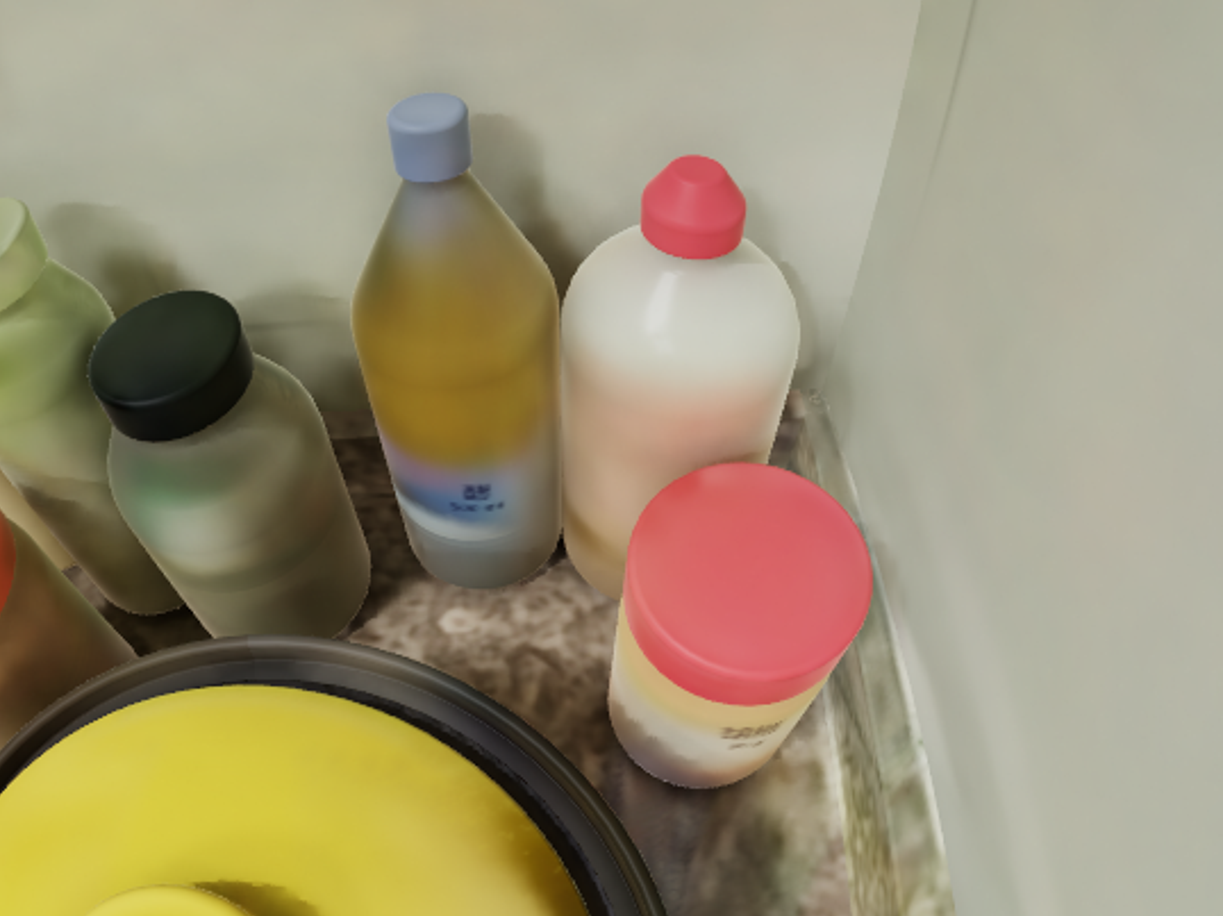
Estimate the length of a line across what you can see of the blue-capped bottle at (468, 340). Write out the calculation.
Real size: about 6.5 cm
Edge pixels: (355, 344), (559, 338)
Size in the image = sqrt((559 - 355)^2 + (344 - 338)^2) = 204 px
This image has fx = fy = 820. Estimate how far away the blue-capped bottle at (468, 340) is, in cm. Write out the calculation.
Distance = focal length * real size / size in the image = 820 * 6.5 / 204 = 26.1 cm
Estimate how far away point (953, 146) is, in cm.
21.2
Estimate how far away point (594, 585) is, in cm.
34.0
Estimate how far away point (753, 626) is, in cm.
20.9
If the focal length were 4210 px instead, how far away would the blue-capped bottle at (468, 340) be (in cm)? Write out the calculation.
Distance = focal length * real size / size in the image = 4210 * 6.5 / 204 = 134.1 cm
